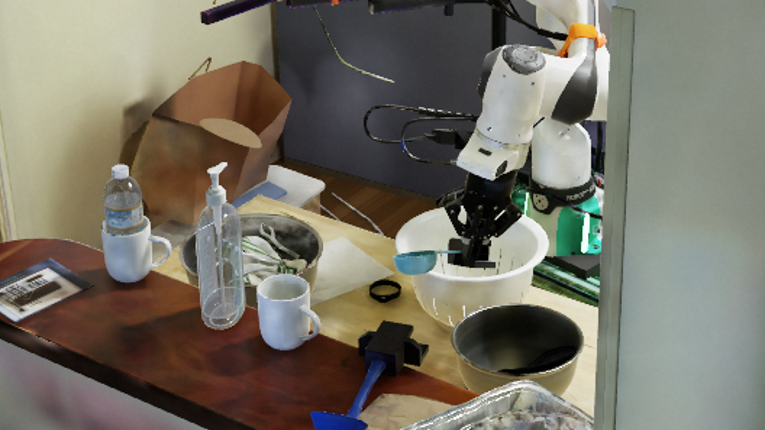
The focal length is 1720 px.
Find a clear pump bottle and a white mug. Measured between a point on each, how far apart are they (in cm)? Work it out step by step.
Clear pump bottle: pixel (228, 238), depth ≈ 270.0 cm
White mug: pixel (289, 316), depth ≈ 266.7 cm
Gap across the image ≈ 15.4 cm
Depth gap = 270.0 - 266.7 = 3.3 cm
Straight-line distance = √(gap across the image² + depth gap²) = √(15.4² + 3.3²) = 15.7 cm
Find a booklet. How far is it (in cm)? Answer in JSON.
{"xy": [44, 294], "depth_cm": 288.7}
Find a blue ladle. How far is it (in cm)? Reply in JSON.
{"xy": [389, 356], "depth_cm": 261.7}
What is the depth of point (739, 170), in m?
1.908
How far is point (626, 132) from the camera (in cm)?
197.8
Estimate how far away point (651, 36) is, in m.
1.908
